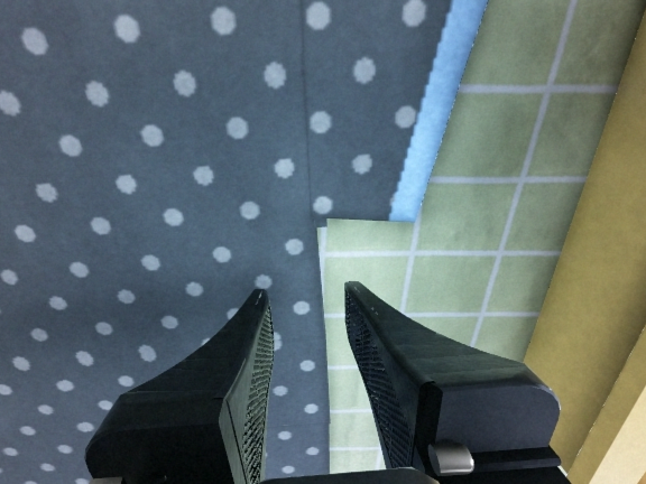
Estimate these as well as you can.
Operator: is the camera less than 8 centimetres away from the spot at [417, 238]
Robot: No
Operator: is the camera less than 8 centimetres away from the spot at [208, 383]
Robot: Yes
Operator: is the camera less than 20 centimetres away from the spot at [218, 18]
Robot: Yes
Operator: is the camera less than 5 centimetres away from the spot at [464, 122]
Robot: No
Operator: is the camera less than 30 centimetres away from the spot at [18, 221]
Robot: Yes
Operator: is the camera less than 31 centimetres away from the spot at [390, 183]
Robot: Yes
